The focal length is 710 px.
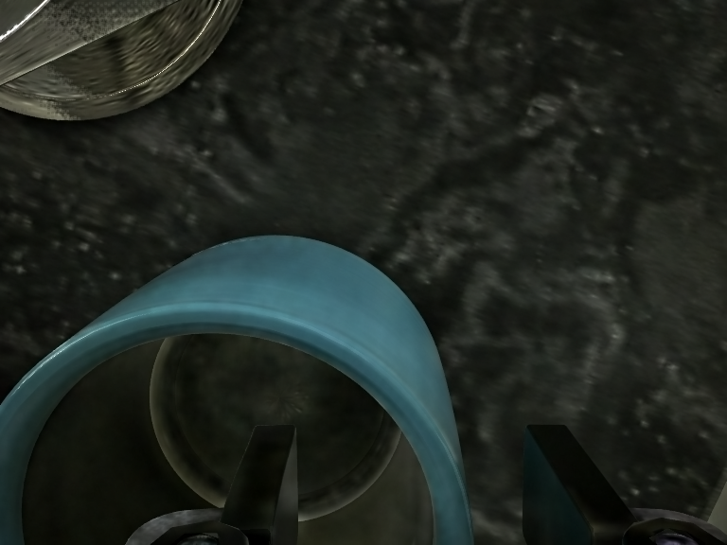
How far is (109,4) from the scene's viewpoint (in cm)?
10.1

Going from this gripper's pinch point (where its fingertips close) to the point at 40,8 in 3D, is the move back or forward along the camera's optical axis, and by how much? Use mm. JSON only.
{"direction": "back", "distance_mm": 27}

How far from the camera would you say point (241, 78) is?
18.4cm

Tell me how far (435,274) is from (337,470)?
5.9cm

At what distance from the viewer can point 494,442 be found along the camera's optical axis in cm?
19.8

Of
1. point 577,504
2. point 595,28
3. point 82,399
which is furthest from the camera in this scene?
point 595,28

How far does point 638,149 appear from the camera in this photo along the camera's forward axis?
0.607 feet

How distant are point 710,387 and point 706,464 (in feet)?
0.073

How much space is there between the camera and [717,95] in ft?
0.599

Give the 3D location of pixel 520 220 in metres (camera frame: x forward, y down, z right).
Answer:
(0.188, -0.014, 0.042)

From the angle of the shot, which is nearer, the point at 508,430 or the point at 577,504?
the point at 577,504

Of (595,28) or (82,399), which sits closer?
(82,399)

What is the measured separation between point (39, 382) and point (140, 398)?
0.231ft

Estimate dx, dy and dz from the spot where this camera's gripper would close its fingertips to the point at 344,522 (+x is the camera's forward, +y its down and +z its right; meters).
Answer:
(0.050, 0.027, -0.013)

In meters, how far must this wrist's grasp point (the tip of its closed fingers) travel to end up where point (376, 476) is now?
0.061

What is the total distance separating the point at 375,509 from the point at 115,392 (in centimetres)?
6.7

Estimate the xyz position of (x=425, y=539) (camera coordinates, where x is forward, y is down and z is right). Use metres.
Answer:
(0.128, 0.048, 0.011)

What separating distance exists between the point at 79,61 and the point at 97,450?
98 millimetres

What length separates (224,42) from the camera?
18.3 centimetres

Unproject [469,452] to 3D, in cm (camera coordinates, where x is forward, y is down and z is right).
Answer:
(19.9, 5.1, 3.0)

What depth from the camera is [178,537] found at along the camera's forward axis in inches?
3.19

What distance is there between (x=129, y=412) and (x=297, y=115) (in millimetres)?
85

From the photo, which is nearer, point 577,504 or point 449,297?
point 577,504

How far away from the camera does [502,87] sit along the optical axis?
0.183m

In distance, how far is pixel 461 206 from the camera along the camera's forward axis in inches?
7.41

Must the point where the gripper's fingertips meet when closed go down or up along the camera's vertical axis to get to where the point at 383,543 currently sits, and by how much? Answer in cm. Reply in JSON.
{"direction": "down", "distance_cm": 2.3}

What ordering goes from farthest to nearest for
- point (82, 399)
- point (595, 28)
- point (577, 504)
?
point (595, 28) > point (82, 399) > point (577, 504)
